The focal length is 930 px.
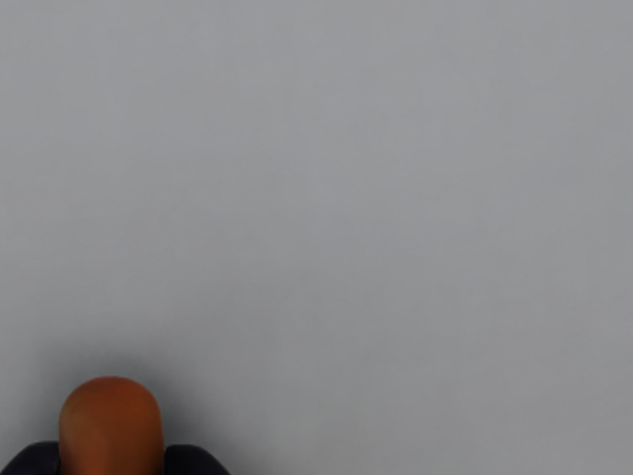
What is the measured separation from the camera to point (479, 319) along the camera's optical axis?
151 mm

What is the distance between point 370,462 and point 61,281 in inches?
2.29

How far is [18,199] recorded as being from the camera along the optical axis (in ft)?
0.444

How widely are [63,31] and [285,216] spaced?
4.3 cm

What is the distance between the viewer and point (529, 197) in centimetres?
14.8

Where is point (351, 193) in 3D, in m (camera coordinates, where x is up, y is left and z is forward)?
(0.007, -0.005, 0.143)

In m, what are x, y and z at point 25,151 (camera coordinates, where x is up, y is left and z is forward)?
(0.013, 0.043, 0.134)

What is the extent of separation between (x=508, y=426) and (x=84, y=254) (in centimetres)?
7.4

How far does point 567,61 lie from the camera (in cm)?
14.5

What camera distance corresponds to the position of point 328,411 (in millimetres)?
150

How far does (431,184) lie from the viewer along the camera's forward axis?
0.145 m

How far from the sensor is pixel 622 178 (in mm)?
150

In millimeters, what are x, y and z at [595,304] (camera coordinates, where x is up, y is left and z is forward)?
(-11, -43, 153)

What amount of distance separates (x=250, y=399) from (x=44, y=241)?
41mm

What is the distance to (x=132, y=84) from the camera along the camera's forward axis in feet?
0.443

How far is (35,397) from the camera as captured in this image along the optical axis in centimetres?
14.1

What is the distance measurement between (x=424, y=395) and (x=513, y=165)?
3.9cm
